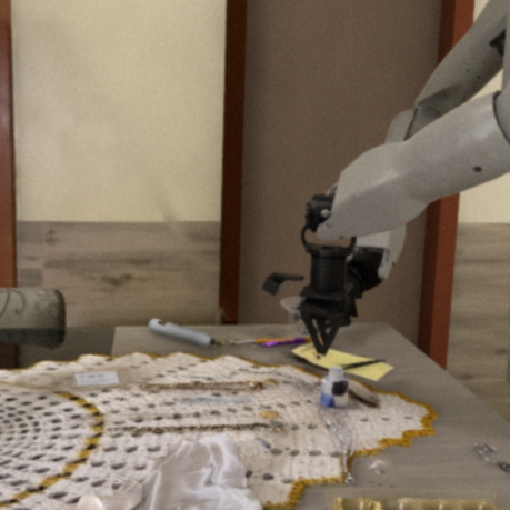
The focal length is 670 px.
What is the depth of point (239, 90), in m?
2.306
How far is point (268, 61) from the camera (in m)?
2.416
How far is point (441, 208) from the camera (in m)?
2.463
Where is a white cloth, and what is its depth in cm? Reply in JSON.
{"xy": [191, 507], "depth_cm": 76.6}
